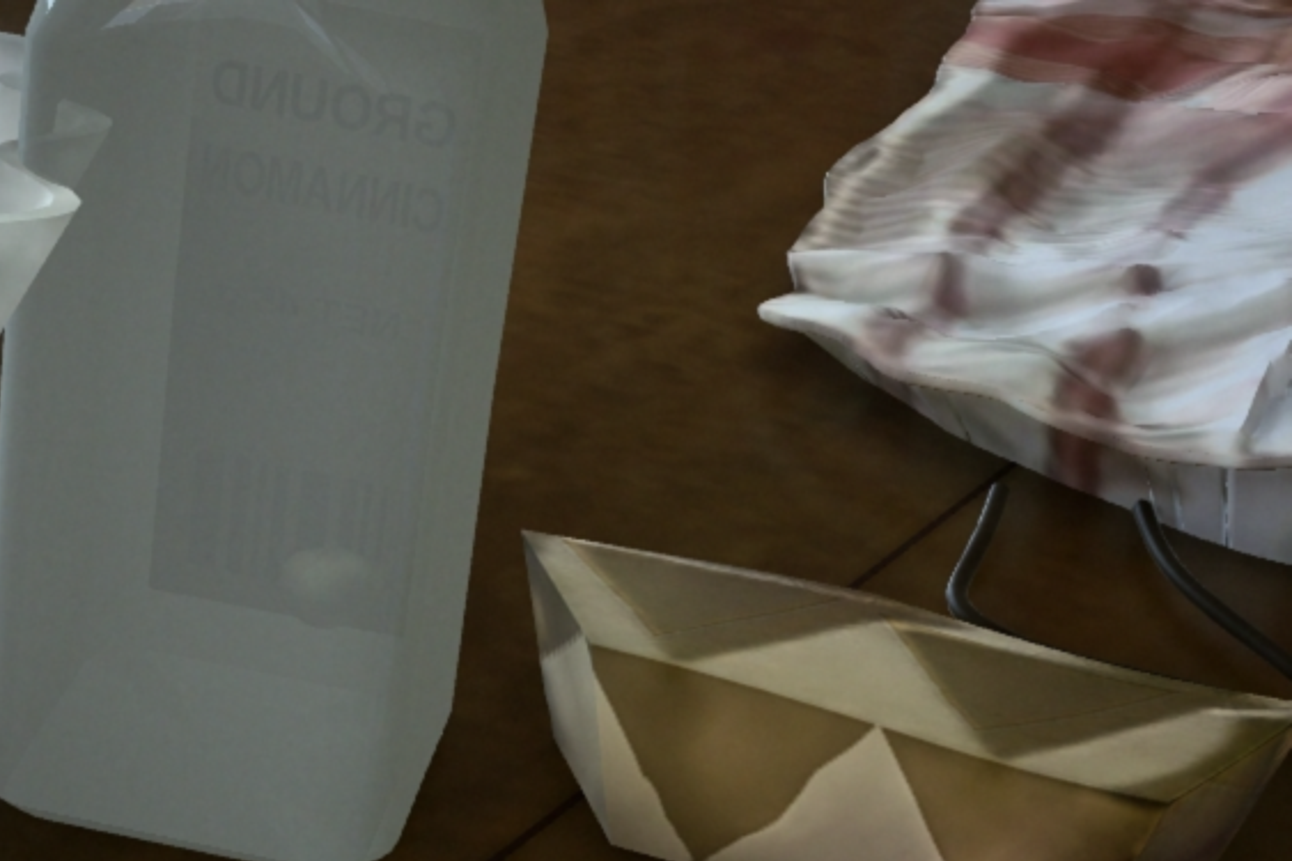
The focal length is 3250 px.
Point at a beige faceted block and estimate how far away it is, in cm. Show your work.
Location: (749, 784)
Edge pixels: (541, 671), (1225, 847)
Span in the image = sqrt((1225 - 541)^2 + (847 - 671)^2) = 706 px
Real span: about 7.2 cm
Distance from the camera = focal length * real span / span in the image = 3250 * 7.2 / 706 = 33.1 cm
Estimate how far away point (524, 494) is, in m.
0.412
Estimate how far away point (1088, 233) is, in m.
0.512
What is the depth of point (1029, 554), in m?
0.414
